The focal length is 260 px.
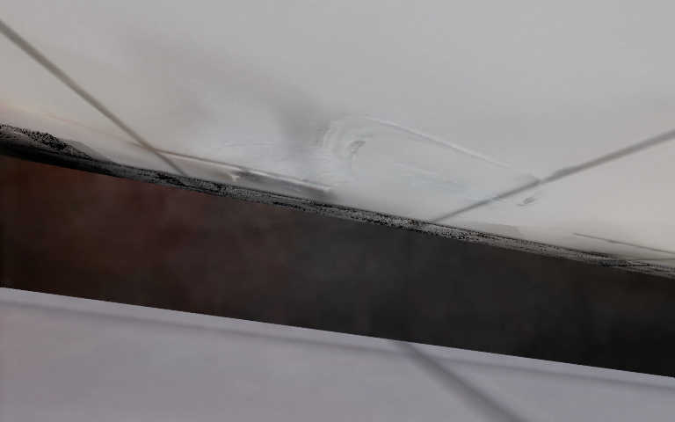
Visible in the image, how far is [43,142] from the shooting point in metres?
0.164

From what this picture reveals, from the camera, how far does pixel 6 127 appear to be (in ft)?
0.485

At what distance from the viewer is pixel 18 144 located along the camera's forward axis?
0.575 feet

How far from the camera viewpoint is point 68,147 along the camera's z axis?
16.5cm

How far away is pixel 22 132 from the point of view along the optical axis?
0.495 ft

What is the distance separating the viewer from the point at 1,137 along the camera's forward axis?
0.166 meters

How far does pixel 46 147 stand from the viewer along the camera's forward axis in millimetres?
172

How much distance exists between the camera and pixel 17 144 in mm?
176
